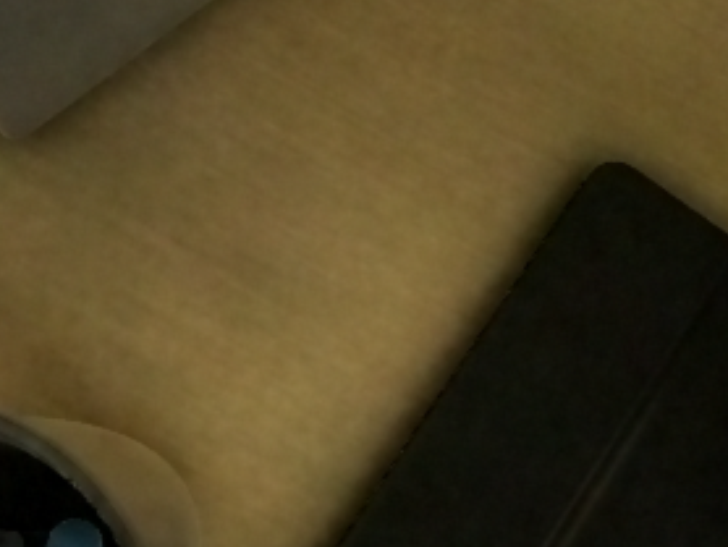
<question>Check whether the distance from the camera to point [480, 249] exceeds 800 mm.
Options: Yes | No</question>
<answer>No</answer>
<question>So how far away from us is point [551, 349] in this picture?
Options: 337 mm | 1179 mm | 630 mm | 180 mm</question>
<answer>337 mm</answer>
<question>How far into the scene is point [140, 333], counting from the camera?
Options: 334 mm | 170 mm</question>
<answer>334 mm</answer>
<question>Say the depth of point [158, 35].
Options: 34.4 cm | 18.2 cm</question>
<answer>34.4 cm</answer>
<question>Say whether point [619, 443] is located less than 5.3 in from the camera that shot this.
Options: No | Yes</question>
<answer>No</answer>
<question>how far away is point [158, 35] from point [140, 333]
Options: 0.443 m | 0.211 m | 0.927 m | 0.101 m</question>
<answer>0.101 m</answer>
